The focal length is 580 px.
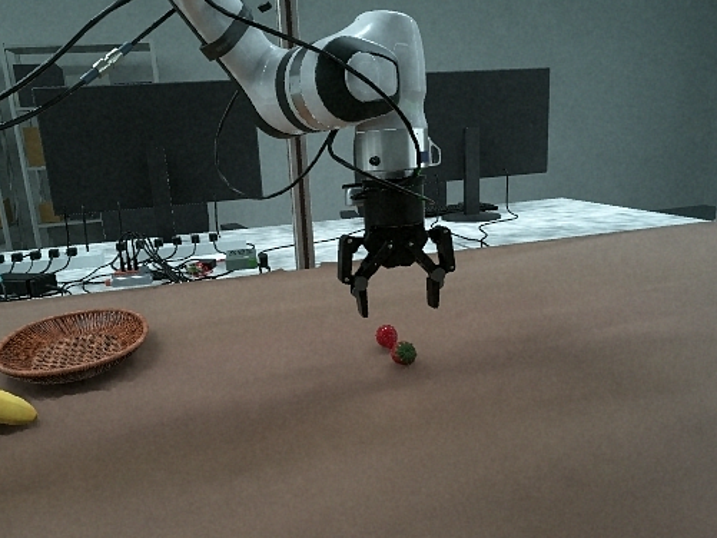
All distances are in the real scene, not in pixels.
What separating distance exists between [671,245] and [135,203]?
142.3 centimetres

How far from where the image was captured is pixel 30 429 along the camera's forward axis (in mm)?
645

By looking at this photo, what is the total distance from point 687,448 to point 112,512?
1.738 feet

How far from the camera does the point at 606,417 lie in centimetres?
62.2

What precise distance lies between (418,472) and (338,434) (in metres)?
0.107

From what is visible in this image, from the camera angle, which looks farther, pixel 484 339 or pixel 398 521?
pixel 484 339

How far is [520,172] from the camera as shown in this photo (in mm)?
2021

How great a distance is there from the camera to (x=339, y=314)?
1.010m

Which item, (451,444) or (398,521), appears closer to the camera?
(398,521)

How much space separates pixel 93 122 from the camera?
1.590 metres

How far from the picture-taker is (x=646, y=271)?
46.74 inches

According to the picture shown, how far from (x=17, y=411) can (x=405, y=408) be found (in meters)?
0.443

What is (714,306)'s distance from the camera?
953 millimetres

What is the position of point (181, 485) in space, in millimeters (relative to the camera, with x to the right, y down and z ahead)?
(-165, 201, 528)

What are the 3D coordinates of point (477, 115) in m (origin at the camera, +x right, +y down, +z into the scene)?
(0.390, -0.506, 1.930)

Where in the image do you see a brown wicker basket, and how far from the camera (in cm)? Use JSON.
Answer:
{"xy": [49, 342], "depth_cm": 91.2}

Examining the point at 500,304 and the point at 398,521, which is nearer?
the point at 398,521

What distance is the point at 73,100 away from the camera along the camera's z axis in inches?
61.57
